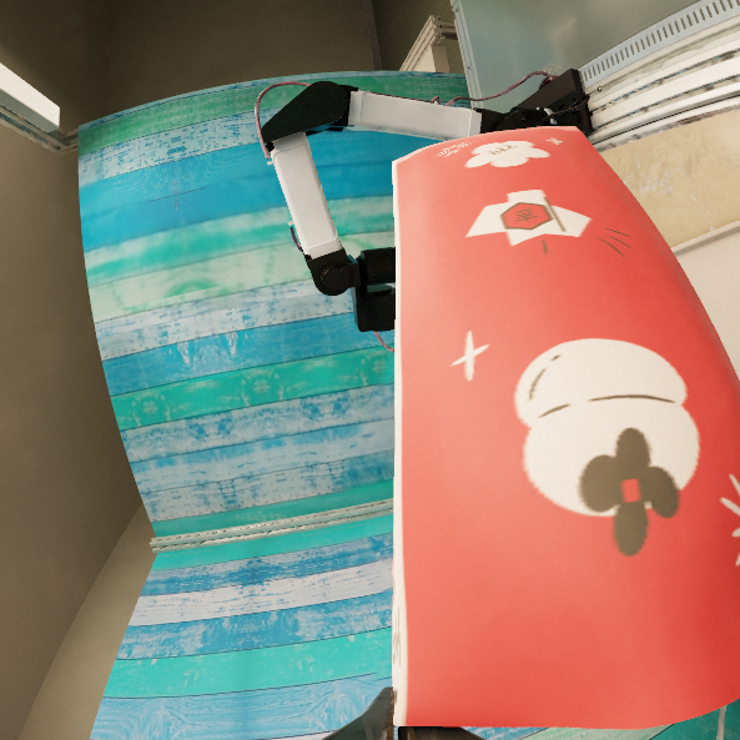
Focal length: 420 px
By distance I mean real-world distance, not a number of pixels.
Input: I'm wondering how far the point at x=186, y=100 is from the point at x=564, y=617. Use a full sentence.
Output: The distance separating the point at x=564, y=617 and the point at x=186, y=100 is roughly 1039 millimetres.
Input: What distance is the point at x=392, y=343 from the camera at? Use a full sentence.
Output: Relative to the camera, the point at x=392, y=343 sits at a depth of 923 millimetres.
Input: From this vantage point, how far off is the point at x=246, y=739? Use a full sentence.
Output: The estimated depth of the point at x=246, y=739 from the camera is 394 millimetres.
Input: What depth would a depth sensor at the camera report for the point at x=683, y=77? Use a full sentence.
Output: From the lens, the point at x=683, y=77 is about 313 millimetres away.
